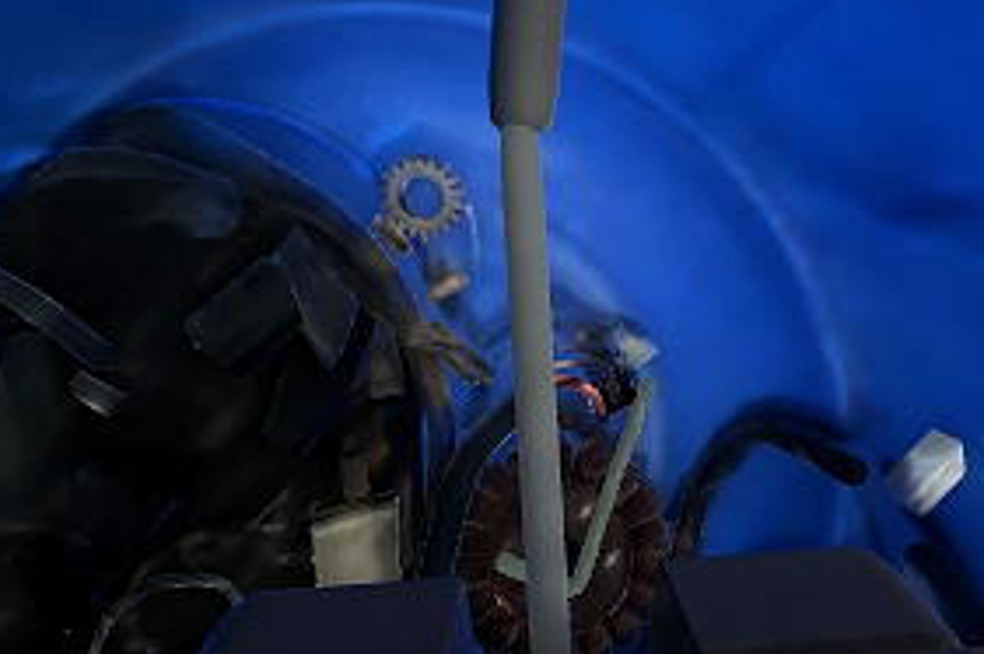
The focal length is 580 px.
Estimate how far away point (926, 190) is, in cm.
18.4
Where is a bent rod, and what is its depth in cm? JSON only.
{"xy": [586, 561], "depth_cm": 26.6}
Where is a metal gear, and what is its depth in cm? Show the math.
Pixel: (400, 215)
Opposite edges: (396, 161), (453, 230)
Apparent size = √((453 - 396)² + (230 - 161)²) = 89 px
True size ≈ 4.5 cm
Depth = focal length · true size / apparent size = 580 · 4.5 / 89 = 29.3 cm
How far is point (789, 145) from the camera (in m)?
0.218
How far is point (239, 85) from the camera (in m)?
0.242
